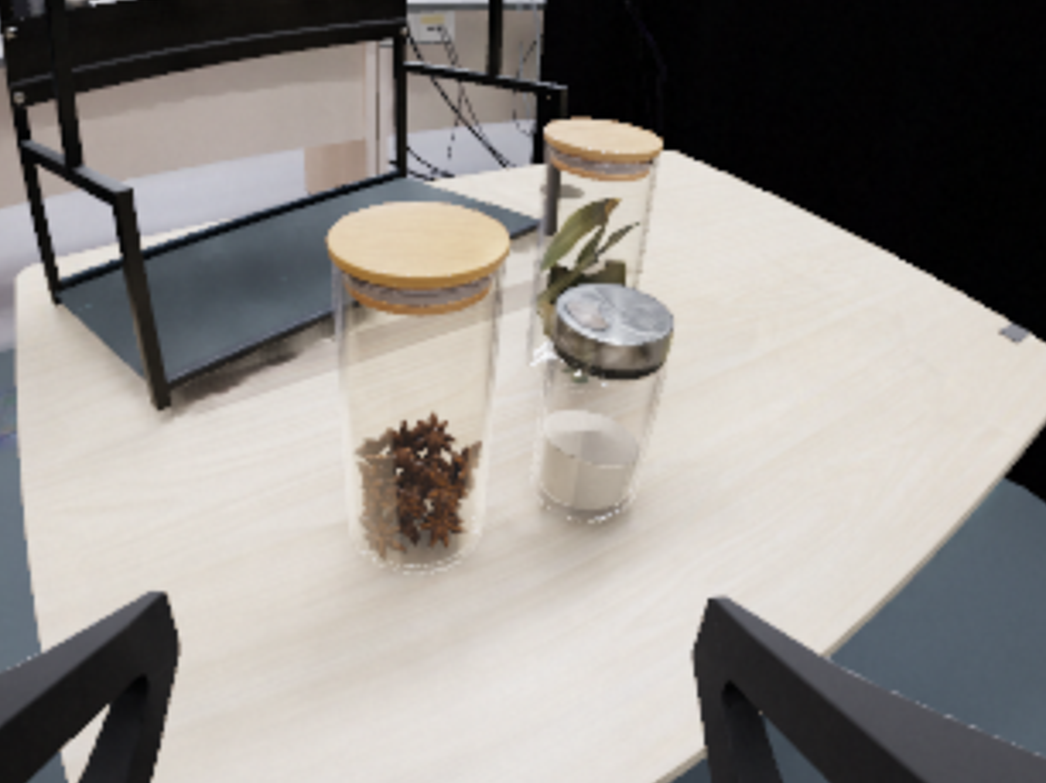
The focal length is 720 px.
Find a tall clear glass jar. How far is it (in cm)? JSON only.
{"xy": [394, 364], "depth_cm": 25.9}
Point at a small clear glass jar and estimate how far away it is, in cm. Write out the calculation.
Pixel: (575, 394)
Opposite edges: (540, 416), (652, 431)
Span in pixels = √((652 - 540)² + (431 - 416)²) = 113 px
True span ≈ 5.4 cm
Distance from the camera = focal length · true span / span in pixels = 720 · 5.4 / 113 = 34.4 cm
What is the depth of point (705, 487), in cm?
37.2
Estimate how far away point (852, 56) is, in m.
1.23
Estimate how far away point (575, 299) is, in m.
0.33
